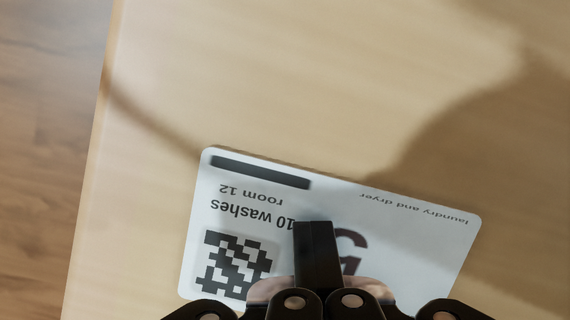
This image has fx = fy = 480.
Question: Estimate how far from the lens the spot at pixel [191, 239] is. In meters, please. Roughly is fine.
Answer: Roughly 0.15 m

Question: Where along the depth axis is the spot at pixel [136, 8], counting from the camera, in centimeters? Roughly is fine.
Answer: Roughly 13 cm

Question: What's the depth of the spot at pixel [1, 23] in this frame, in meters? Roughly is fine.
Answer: Roughly 0.56 m

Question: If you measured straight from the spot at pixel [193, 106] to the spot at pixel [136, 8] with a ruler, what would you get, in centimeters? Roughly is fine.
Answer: Roughly 3 cm

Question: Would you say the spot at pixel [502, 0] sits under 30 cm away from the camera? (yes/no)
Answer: Yes

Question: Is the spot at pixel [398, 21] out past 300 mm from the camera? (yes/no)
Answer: No

